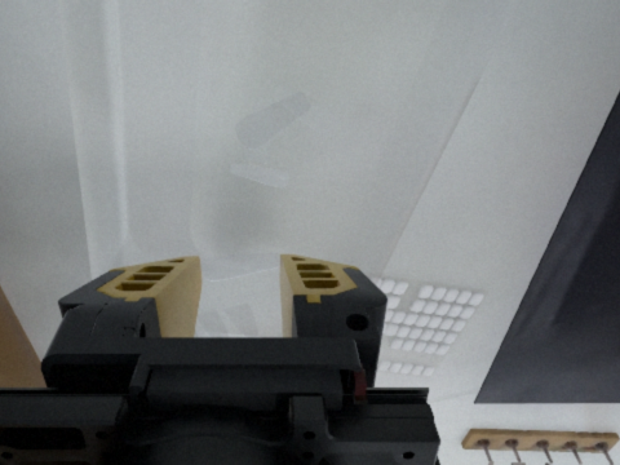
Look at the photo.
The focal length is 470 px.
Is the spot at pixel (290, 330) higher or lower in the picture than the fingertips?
Lower.
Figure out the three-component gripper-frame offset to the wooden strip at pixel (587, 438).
Right 10 inches, down 8 inches, forward 3 inches.
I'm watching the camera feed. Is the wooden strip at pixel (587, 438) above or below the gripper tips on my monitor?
Below.
